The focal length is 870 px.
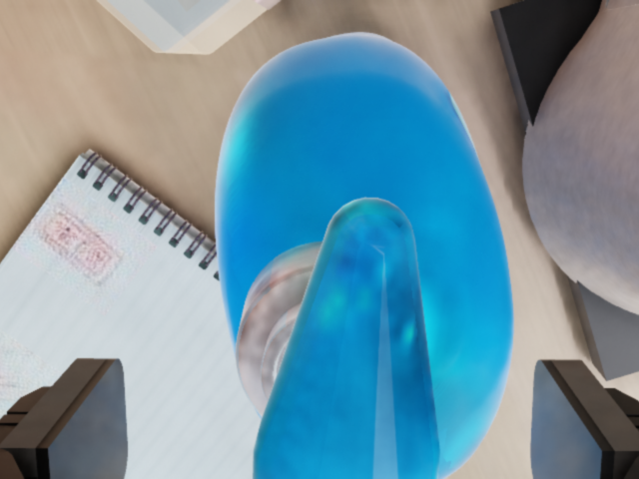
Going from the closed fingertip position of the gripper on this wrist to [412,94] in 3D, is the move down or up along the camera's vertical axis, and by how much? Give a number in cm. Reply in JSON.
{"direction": "up", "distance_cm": 6.4}

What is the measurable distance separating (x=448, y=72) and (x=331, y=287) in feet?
0.931

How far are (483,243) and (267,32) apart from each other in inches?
8.71

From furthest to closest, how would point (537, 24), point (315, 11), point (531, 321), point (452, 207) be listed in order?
point (531, 321), point (315, 11), point (537, 24), point (452, 207)

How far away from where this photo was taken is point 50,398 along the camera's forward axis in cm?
12.6

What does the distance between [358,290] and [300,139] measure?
85mm

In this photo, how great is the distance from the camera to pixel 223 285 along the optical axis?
0.666 feet

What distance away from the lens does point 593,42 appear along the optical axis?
13.52 inches

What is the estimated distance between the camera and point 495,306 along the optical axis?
0.631 feet

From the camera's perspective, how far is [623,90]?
0.302m

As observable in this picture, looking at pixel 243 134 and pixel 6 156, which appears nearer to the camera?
pixel 243 134

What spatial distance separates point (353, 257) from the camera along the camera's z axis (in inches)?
4.63

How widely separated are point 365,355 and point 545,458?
39 mm

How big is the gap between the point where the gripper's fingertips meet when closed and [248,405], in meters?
0.268

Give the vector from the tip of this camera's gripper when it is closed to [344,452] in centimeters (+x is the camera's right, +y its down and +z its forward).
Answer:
(0.2, 0.1, -2.5)

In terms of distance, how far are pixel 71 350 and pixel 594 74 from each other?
0.261m

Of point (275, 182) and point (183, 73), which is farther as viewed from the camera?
point (183, 73)

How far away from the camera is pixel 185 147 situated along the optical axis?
0.396 metres

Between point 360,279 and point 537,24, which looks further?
point 537,24

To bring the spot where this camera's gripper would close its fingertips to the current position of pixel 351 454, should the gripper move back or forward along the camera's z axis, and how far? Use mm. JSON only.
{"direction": "back", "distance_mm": 25}

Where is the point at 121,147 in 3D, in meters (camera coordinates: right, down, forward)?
(-0.091, -0.042, 0.397)

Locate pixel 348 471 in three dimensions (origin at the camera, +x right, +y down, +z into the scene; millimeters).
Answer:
(4, 33, 124)

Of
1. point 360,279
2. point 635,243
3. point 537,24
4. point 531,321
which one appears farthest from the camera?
point 531,321

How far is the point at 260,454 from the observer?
128 millimetres

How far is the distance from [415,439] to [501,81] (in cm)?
28.7

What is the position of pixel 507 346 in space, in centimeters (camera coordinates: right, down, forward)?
(4.3, 2.4, 19.6)

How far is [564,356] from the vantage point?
41.1 centimetres
